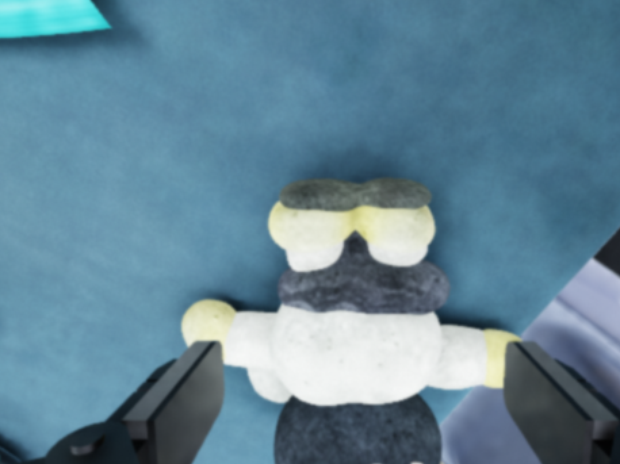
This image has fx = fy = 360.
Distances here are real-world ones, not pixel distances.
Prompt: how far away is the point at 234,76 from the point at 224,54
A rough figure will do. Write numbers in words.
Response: One centimetre

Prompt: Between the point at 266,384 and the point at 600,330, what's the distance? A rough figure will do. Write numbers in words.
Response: Thirty-three centimetres

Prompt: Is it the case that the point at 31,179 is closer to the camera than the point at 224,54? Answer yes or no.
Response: No

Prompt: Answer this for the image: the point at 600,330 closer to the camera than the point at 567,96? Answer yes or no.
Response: No

